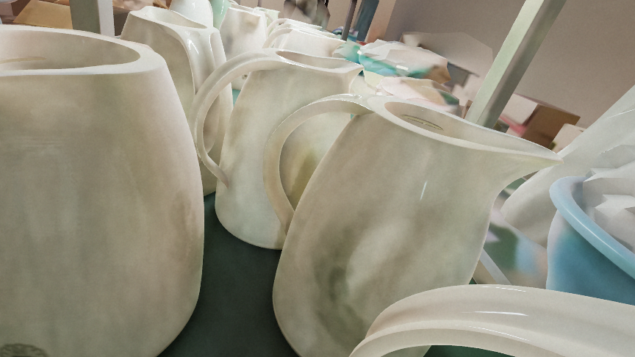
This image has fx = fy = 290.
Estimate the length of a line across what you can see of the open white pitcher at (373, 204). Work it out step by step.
Actual span ≈ 21.6 cm
Edges: (278, 325), (446, 112)
Apparent span = √((446 - 278)² + (325 - 112)²) = 271 px
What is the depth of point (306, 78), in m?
0.263
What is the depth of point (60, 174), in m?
0.126
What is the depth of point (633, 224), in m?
0.291
